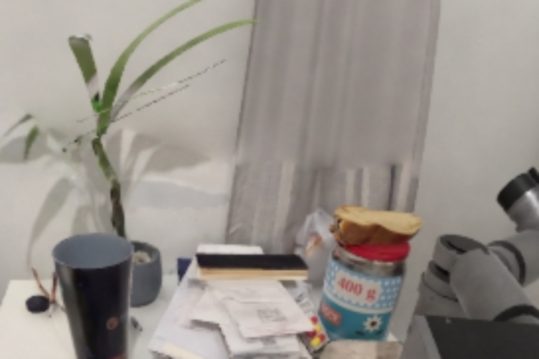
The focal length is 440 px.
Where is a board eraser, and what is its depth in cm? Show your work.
Location: (287, 267)
Endpoints: (195, 266), (307, 266)
Span in the image = 307 - 195 = 112 px
Physical span ≈ 14.0 cm
Depth = focal length * physical span / span in the image = 440 * 14.0 / 112 = 55.0 cm
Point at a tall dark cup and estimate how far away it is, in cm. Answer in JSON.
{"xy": [97, 302], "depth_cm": 36.5}
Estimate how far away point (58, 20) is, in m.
0.482
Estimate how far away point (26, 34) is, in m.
0.474
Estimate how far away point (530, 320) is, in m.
0.221
